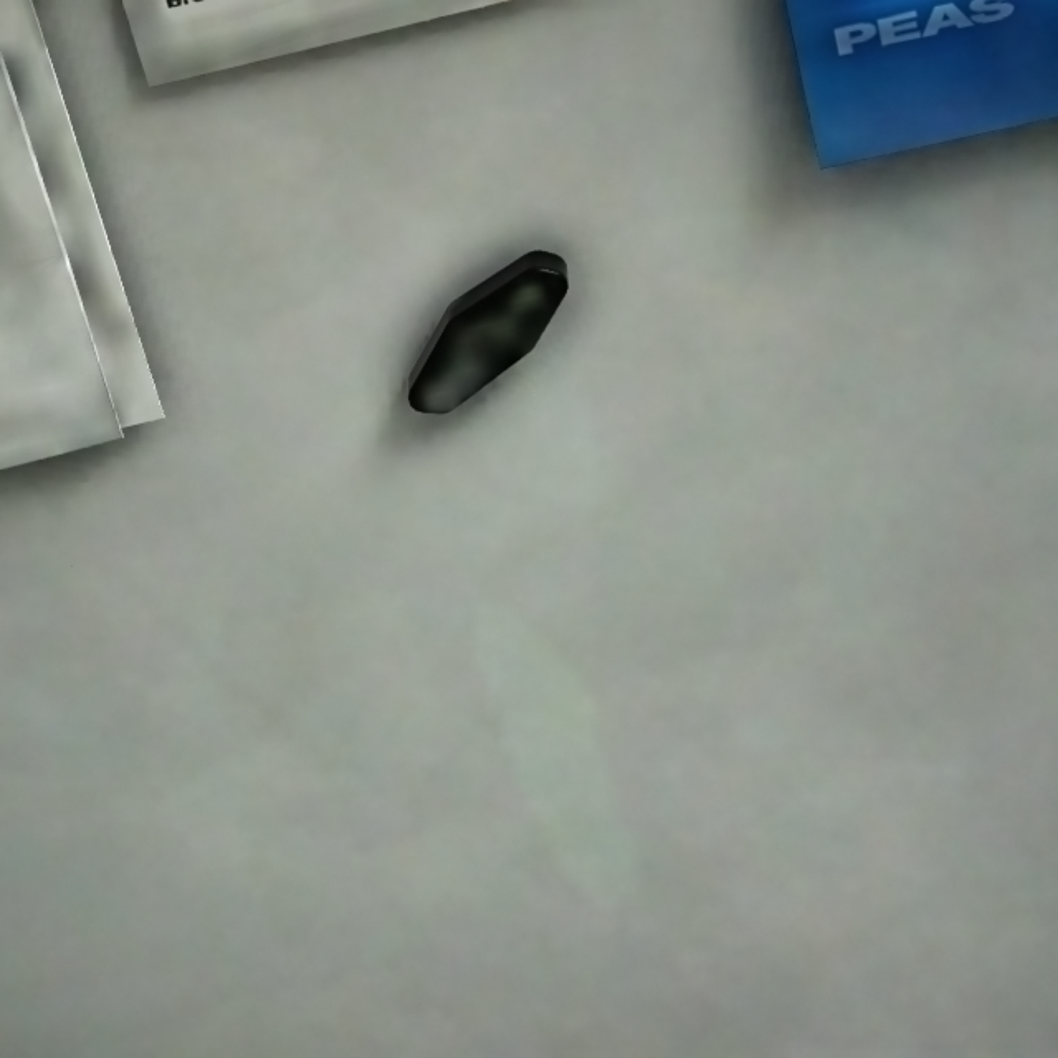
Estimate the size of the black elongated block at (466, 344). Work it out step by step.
Physical size: about 3.5 cm
Edges: (408, 389), (566, 269)
Apparent size = sqrt((566 - 408)^2 + (389 - 269)^2) = 198 px
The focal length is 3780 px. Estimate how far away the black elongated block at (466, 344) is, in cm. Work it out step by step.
Distance from the camera = focal length * physical size / apparent size = 3780 * 3.5 / 198 = 66.8 cm
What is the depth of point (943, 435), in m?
0.662
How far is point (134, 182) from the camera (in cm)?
63.4
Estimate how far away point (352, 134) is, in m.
0.631
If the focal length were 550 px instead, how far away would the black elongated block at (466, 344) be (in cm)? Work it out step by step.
Distance from the camera = focal length * physical size / apparent size = 550 * 3.5 / 198 = 9.7 cm
